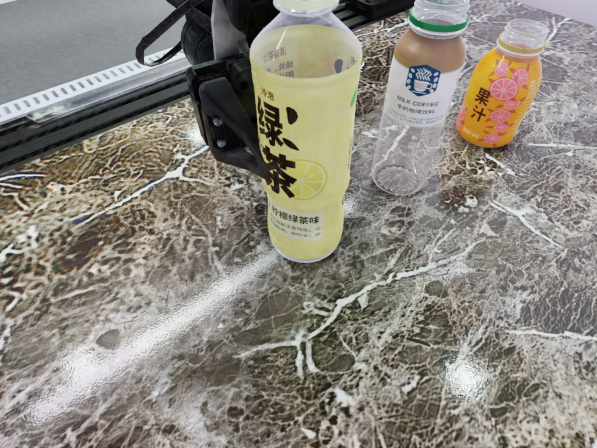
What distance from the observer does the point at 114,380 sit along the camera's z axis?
0.268 meters

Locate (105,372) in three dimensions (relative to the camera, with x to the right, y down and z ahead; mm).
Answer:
(-131, 101, 272)

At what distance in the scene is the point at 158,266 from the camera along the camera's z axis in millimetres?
329

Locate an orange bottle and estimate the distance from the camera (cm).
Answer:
(516,62), 36.8 cm

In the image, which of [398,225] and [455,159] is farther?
[455,159]

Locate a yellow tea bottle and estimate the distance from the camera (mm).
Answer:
(297, 96), 208 mm

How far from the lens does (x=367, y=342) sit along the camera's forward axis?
0.938ft

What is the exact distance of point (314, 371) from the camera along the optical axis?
0.272 m

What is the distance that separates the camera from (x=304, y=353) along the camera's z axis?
0.281m

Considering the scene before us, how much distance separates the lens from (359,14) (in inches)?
26.31

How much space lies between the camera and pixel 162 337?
0.946ft

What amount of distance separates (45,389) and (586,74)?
693 millimetres

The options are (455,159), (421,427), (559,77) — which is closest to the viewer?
(421,427)

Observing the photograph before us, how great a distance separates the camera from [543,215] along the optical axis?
367 millimetres

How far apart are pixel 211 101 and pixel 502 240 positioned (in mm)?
268

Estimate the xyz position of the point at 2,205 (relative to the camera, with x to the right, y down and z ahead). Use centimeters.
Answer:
(-27.8, -1.7, 37.4)

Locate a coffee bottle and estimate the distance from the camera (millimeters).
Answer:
(427, 52), 281 millimeters

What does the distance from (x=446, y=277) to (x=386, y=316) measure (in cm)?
6.4

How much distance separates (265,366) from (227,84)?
196 mm

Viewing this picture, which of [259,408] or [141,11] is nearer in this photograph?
[259,408]
